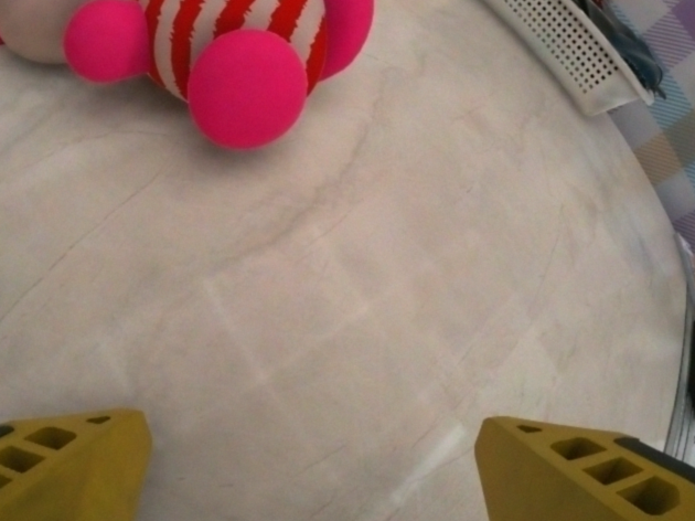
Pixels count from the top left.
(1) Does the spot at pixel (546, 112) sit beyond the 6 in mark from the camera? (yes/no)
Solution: Yes
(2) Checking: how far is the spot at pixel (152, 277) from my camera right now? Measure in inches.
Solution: 4.9 in
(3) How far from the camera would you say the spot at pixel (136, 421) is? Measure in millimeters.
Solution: 79 mm
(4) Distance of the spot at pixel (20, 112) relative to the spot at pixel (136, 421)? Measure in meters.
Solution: 0.146 m
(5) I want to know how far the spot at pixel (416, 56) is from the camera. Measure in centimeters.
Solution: 27.2 cm
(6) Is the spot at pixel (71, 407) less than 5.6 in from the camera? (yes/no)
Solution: Yes
